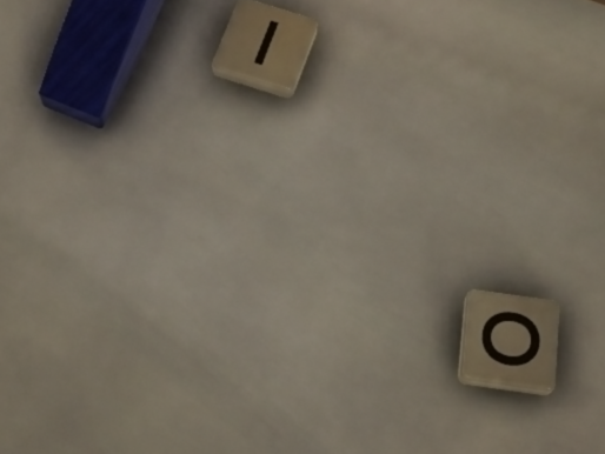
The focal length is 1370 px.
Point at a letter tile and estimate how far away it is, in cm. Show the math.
Location: (273, 55)
Opposite edges: (224, 34), (305, 61)
Size in pixels = √((305 - 224)² + (61 - 34)²) = 85 px
Real size ≈ 1.9 cm
Distance = focal length × real size / size in pixels = 1370 × 1.9 / 85 = 30.6 cm
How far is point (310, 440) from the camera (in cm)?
26.9
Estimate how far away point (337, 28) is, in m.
0.306
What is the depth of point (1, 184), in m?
0.291
